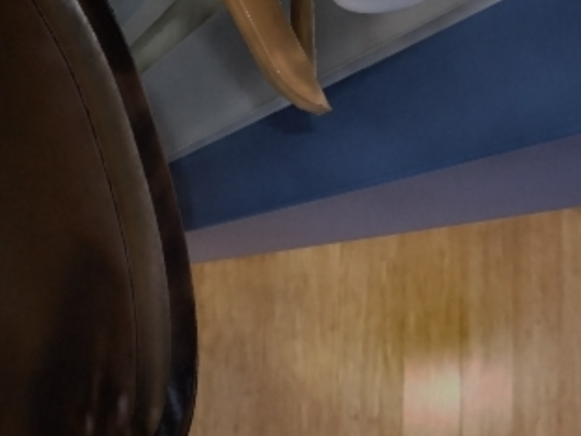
Q1. What depth does the camera see the surface at (339, 161) at? In cm, please. Reply in plain English.
A1. 40.5 cm, roughly.

Q2. Checking: how far is the surface at (445, 243) from my camera right now? In cm, please. Reply in plain English.
A2. Depth: 148.6 cm.

Q3. Under 300 cm from the camera, the surface at (520, 248)?
A3. Yes

Q4. How far would I have to move to get from the surface at (542, 256) to the surface at (339, 161) in a straight line? In cm, please. Reply in plain English.
A4. About 129.8 cm apart.

Q5. Can you tell if the surface at (36, 382) is closer to the camera than the surface at (384, 153)?
A5. No

Q6. Give the 3D distance separating the surface at (520, 248) and the surface at (445, 243). In cm, please. Reply in plain English.
A6. Estimated: 19.3 cm.

Q7. is the surface at (542, 256) behind the surface at (51, 302) depth-wise
A7. Yes

